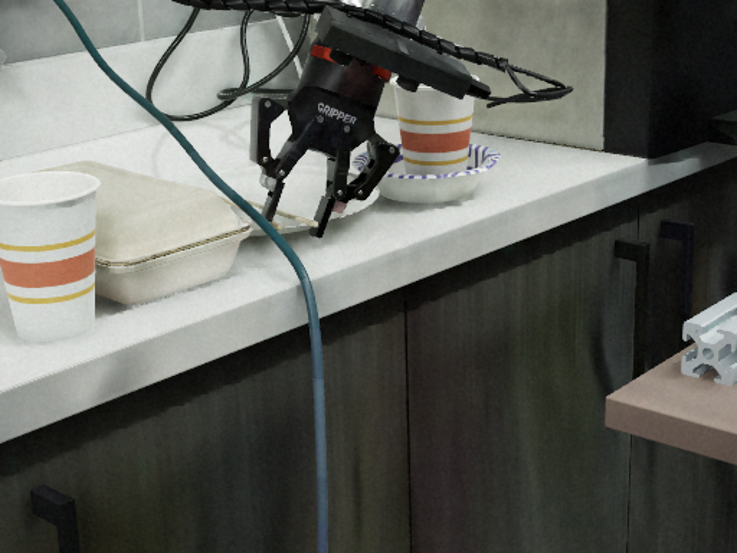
Tell which is farther away: the paper cup at (x=32, y=277) or the surface at (x=706, y=293).
The surface at (x=706, y=293).

From where this photo was taken, how far away is the surface at (x=161, y=7) in m?
1.73 meters.

The surface at (x=212, y=234): less than 0.4 meters from camera? Answer yes or no.
No.

